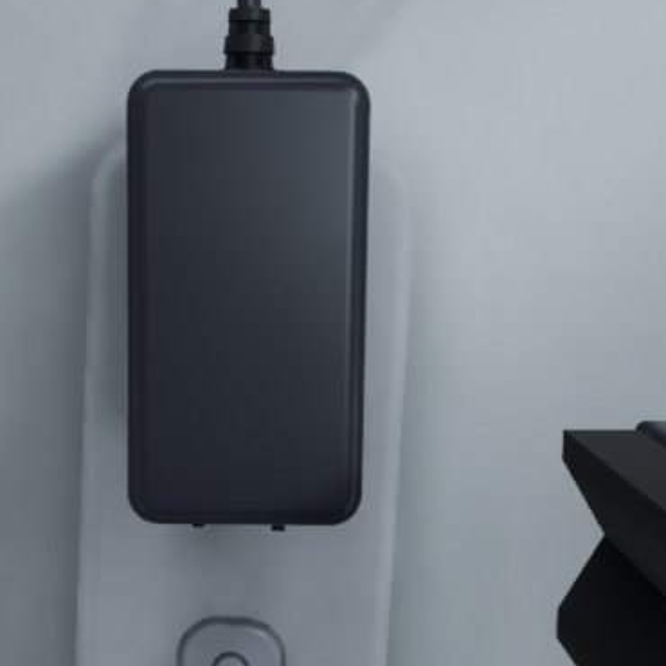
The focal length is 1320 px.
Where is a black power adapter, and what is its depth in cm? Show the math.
Location: (269, 315)
Edges: (126, 266), (366, 266)
Span in the image = 366 − 126 = 240 px
Physical span ≈ 2.9 cm
Depth = focal length × physical span ÷ span in the image = 1320 × 2.9 ÷ 240 = 15.9 cm
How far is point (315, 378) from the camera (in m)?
0.16
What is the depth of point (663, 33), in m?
0.23
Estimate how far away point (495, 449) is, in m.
0.24
